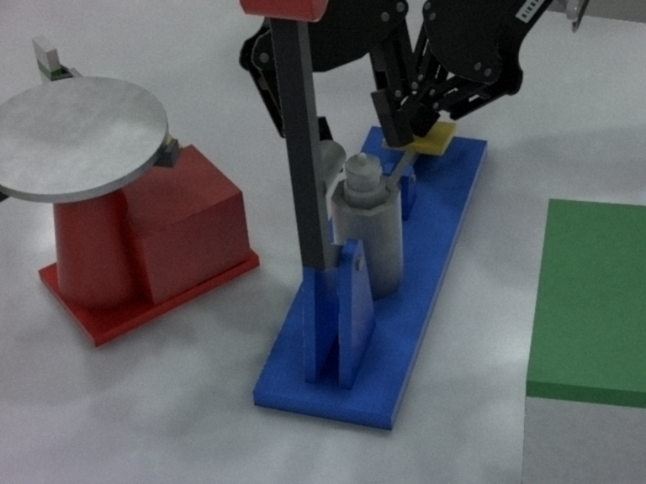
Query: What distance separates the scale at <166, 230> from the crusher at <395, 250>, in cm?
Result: 12.7
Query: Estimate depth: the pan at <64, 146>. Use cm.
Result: 75.2
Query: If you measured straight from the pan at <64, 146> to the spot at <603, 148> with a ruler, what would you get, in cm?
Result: 34.9
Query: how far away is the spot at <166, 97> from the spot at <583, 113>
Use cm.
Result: 28.2
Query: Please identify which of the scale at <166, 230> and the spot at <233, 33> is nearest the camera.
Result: scale at <166, 230>
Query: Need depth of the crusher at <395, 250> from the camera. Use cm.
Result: 78.0
